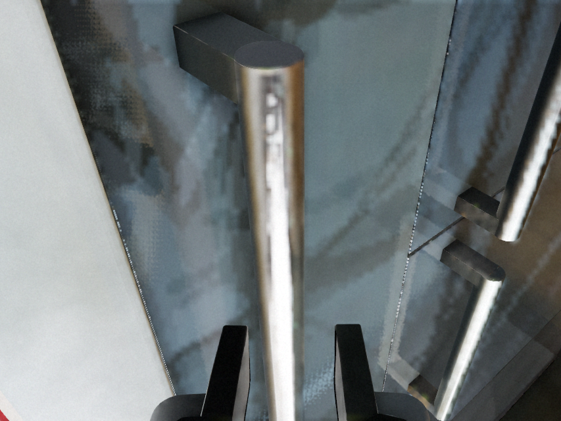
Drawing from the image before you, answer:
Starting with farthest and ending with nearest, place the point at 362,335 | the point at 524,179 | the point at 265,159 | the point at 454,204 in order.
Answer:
1. the point at 454,204
2. the point at 524,179
3. the point at 362,335
4. the point at 265,159

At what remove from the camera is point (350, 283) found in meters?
0.254

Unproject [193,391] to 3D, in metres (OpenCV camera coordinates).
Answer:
(-0.036, 0.076, 0.213)

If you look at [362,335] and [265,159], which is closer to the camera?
[265,159]

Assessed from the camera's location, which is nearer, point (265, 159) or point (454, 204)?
point (265, 159)

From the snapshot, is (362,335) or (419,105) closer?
(362,335)

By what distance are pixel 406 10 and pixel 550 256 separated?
432mm

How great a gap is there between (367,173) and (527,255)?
0.311 meters

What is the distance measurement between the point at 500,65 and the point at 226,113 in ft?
0.514

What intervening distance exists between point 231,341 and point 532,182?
7.10 inches

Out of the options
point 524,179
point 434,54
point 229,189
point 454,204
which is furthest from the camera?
point 454,204

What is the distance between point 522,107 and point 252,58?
22.4 cm

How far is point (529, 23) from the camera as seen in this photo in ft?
0.772

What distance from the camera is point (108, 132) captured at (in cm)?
12.8

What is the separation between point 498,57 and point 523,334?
518mm

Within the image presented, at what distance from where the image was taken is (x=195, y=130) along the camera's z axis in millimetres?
144

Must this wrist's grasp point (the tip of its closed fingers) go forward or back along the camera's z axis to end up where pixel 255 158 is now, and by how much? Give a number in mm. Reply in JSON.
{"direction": "back", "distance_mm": 31}

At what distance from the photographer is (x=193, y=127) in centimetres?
14.3

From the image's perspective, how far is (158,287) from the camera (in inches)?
6.58

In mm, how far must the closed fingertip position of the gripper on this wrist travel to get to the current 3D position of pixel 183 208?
55

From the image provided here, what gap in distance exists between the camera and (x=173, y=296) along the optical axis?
0.572 ft

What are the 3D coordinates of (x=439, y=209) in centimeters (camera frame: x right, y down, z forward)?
(8.8, -0.1, 27.8)

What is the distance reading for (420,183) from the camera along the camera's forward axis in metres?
0.247

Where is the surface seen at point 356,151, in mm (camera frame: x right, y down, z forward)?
(30, -23, 199)

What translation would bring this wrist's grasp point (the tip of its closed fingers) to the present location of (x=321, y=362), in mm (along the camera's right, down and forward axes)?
(19, 43, 132)

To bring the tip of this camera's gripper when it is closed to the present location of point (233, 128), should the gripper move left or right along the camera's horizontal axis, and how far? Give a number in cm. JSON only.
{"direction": "left", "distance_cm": 1.8}

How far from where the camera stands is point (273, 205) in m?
0.127
